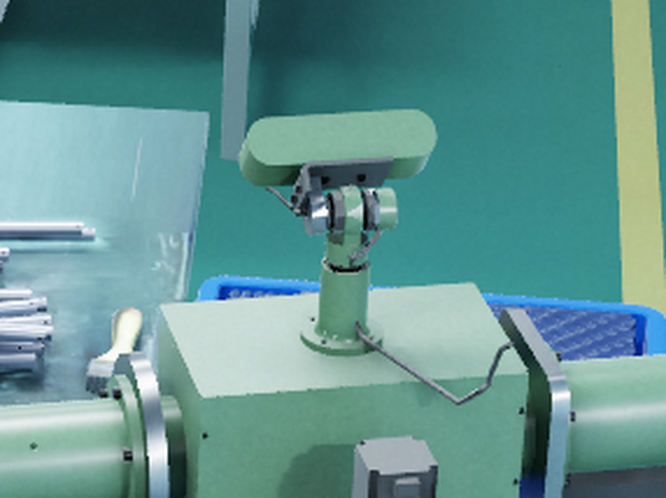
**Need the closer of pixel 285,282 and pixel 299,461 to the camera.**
Pixel 299,461, by the look of it.

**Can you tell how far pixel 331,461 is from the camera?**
10.1 feet or so.

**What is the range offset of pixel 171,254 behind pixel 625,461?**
Estimated 3.0 feet.

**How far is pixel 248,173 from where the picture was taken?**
Approximately 10.1 feet.

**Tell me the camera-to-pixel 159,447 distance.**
10.0 feet or so.

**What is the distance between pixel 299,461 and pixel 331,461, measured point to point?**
Estimated: 0.1 feet.

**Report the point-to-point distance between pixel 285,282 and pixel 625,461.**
Around 6.7 feet.

